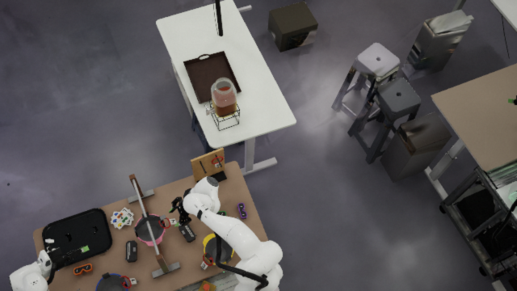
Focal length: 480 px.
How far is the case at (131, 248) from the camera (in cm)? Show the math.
Real size ≈ 11.7 cm
Edges: (131, 240), (131, 262)
Apparent size = 262 − 240 = 22 px
Distance from the camera = focal length × real size / apparent size = 480 × 11.7 / 22 = 255.3 cm
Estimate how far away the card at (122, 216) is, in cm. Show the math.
Real size ≈ 10.9 cm
Edges: (115, 225), (129, 210)
Apparent size = √((129 − 115)² + (225 − 210)²) = 21 px
Distance from the camera = focal length × real size / apparent size = 480 × 10.9 / 21 = 249.1 cm
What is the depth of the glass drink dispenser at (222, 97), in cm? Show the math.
Real size ≈ 14.5 cm
Edges: (211, 97), (236, 97)
Apparent size = 236 − 211 = 25 px
Distance from the camera = focal length × real size / apparent size = 480 × 14.5 / 25 = 278.4 cm
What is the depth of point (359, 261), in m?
3.506
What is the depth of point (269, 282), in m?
2.030
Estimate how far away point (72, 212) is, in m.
3.601
